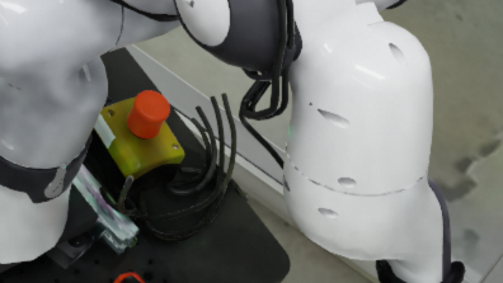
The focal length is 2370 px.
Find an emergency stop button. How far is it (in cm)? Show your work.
Location: (155, 112)
Opposite edges: (137, 136), (159, 92)
Size in the image = √((159 - 137)² + (136 - 92)²) = 49 px
True size ≈ 5.0 cm
Distance from the camera = focal length · true size / size in the image = 2370 · 5.0 / 49 = 241.8 cm
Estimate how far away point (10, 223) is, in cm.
225.4
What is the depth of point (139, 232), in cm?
241.5
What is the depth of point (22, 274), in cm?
234.0
